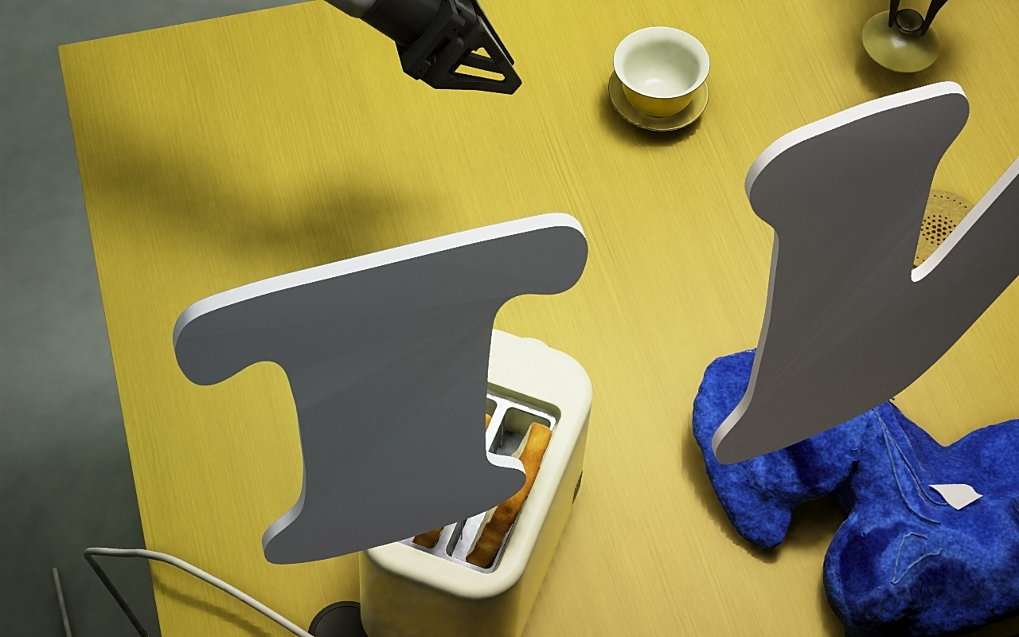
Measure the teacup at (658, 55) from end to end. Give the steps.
Actual size ≈ 8.7 cm
Endpoints: (646, 27), (682, 108)
Size in the image = √((682 − 646)² + (108 − 27)²) = 89 px
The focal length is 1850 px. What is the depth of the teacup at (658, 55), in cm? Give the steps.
Depth = focal length × actual size ÷ size in the image = 1850 × 8.7 ÷ 89 = 180.8 cm
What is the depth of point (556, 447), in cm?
139.0
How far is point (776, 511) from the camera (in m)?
1.515
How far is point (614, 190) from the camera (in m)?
1.722
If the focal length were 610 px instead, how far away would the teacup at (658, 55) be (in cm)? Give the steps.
Depth = focal length × actual size ÷ size in the image = 610 × 8.7 ÷ 89 = 59.6 cm
